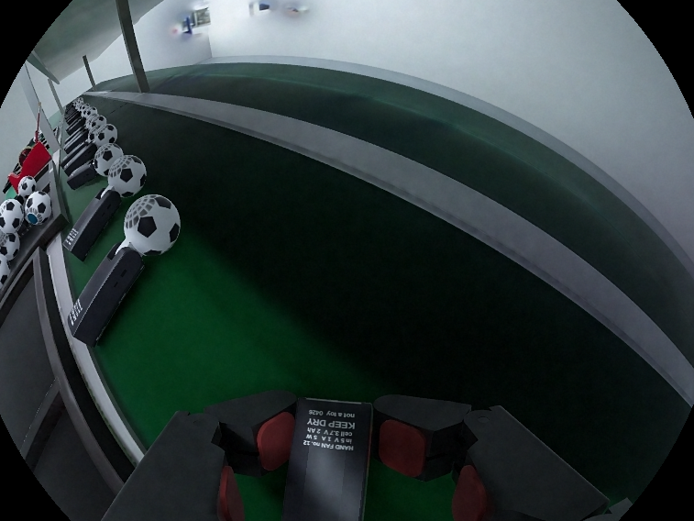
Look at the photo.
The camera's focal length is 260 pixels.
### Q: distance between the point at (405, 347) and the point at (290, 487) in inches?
5.3 in

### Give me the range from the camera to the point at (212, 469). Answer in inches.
2.6 in

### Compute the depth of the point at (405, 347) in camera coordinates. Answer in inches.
7.7 in

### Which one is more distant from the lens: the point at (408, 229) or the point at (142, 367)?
The point at (408, 229)

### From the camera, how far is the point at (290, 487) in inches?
4.0 in

